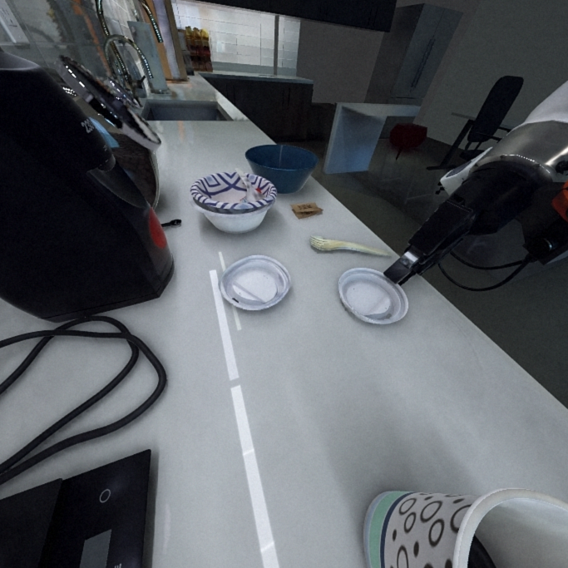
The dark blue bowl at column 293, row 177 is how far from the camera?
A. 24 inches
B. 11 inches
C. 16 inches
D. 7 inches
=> C
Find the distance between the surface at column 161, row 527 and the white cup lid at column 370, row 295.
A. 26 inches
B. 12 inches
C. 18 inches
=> B
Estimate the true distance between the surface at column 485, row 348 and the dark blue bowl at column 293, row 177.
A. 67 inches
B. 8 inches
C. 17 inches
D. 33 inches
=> C
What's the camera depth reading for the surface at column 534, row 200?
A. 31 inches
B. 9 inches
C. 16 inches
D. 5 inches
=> B
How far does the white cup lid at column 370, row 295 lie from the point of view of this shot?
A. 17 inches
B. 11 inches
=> B
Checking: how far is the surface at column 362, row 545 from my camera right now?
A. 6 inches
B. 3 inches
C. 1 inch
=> A
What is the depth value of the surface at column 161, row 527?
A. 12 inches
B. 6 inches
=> B
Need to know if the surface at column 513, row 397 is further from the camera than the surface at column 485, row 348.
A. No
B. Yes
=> A
